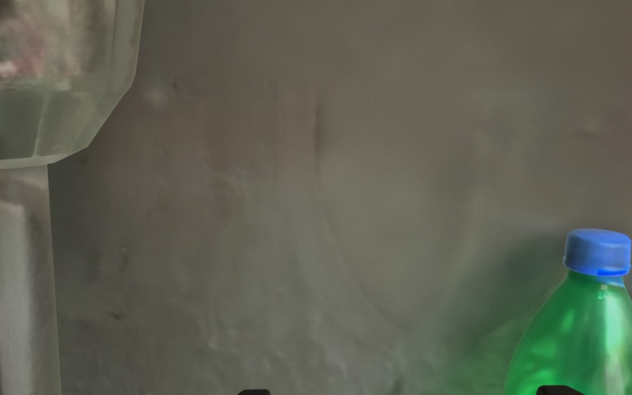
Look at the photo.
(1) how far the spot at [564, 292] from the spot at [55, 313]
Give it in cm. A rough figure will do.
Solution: It comes to 29 cm.
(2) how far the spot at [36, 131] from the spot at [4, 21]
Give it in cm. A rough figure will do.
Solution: It comes to 2 cm.
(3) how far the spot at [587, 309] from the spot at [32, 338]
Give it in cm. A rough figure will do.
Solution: It comes to 29 cm.
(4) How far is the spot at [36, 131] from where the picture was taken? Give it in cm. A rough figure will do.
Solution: It's 12 cm away.
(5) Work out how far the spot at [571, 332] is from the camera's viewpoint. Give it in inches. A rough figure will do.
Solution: Depth: 14 in.
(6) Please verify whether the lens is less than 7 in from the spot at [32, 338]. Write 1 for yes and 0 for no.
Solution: 1
